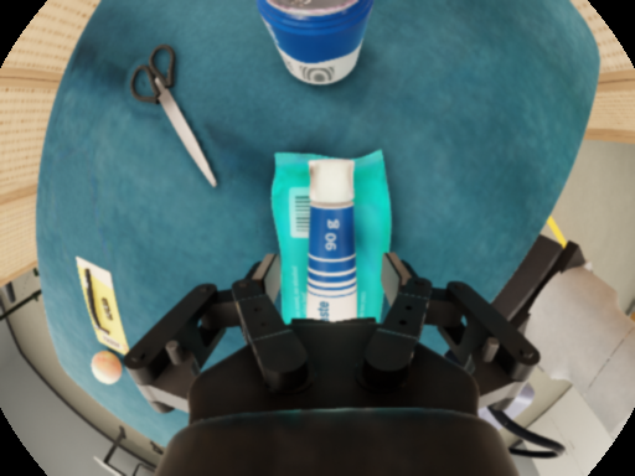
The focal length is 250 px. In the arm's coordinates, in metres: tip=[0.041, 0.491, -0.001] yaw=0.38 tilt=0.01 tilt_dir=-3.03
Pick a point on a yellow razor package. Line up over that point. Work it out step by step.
Yellow razor package: pixel (106, 298)
Spot straight below the gripper: (330, 257)
Gap right in the image ~ -0.343 m
Gap up in the image ~ -0.102 m
Image right, in the arm's axes = (cos(yaw), sin(yaw)) = (cos(0.38), sin(0.38)) = (0.929, 0.371)
Image up, in the arm's axes = (-sin(yaw), cos(yaw)) = (-0.371, 0.929)
Move = gap right * image right + gap up * image up = -0.343 * (0.929, 0.371) + (-0.102) * (-0.371, 0.929) = (-0.281, -0.222) m
Goal = tip + move = (0.041, 0.491) + (-0.281, -0.222) = (-0.240, 0.269) m
Distance to move = sqrt((-0.281)**2 + (-0.222)**2) = 0.358 m
Lined up already (within 0.02 m)? 0.358 >= 0.02, so no
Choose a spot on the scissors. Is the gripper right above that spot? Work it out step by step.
Scissors: pixel (185, 133)
Spot straight below the gripper: (330, 257)
Gap right in the image ~ -0.137 m
Gap up in the image ~ 0.102 m
Image right, in the arm's axes = (cos(yaw), sin(yaw)) = (cos(0.38), sin(0.38)) = (0.929, 0.371)
Image up, in the arm's axes = (-sin(yaw), cos(yaw)) = (-0.371, 0.929)
Move = gap right * image right + gap up * image up = -0.137 * (0.929, 0.371) + 0.102 * (-0.371, 0.929) = (-0.165, 0.044) m
Goal = tip + move = (0.041, 0.491) + (-0.165, 0.044) = (-0.124, 0.535) m
Distance to move = sqrt((-0.165)**2 + 0.044**2) = 0.171 m
Lined up (within 0.02 m)? 0.171 >= 0.02, so no
